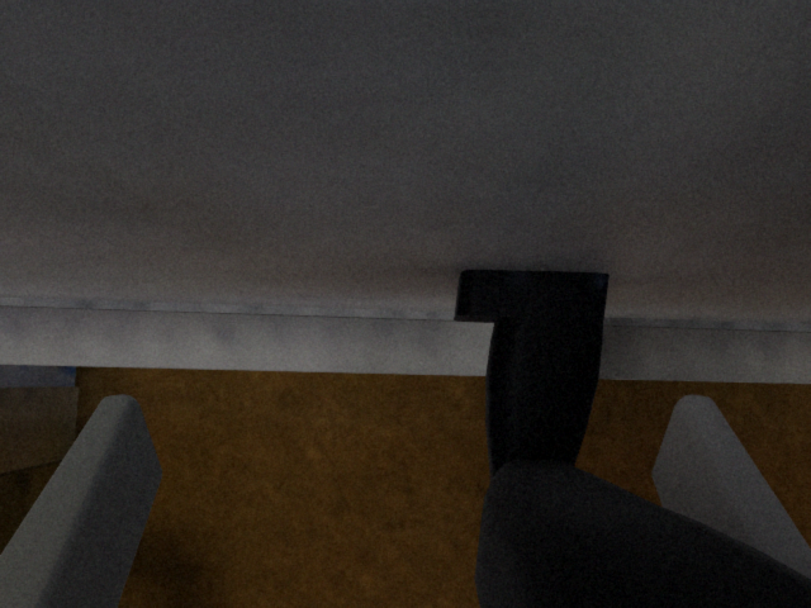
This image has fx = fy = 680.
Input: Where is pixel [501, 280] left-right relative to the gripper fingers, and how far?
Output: Just about 2.0 centimetres to the right.
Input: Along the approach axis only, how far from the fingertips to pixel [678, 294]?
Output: Around 7.0 centimetres to go.
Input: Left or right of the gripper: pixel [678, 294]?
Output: Right, no doubt.
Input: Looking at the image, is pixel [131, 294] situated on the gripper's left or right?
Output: I'm going with left.
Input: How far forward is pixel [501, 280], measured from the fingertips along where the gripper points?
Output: 4.6 centimetres along the approach axis.
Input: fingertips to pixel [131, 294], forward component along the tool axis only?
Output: 10.7 centimetres along the approach axis.
